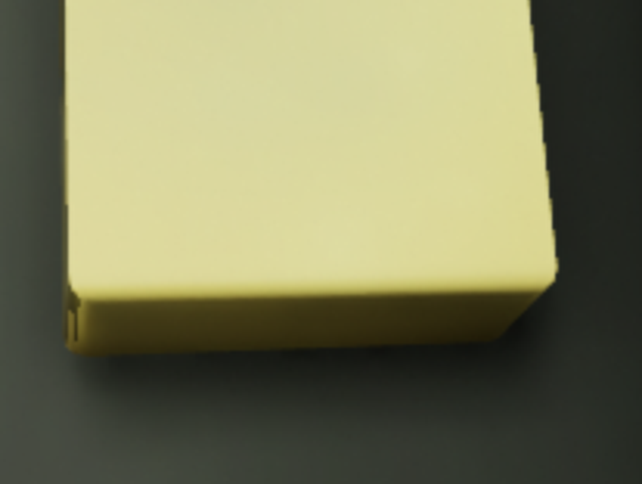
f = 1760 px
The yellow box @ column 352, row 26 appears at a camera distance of 0.246 m.
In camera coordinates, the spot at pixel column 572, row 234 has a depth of 0.270 m.
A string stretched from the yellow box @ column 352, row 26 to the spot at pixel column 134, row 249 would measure 0.045 m.
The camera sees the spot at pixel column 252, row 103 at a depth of 0.240 m.
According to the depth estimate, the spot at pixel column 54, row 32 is 0.274 m from the camera.
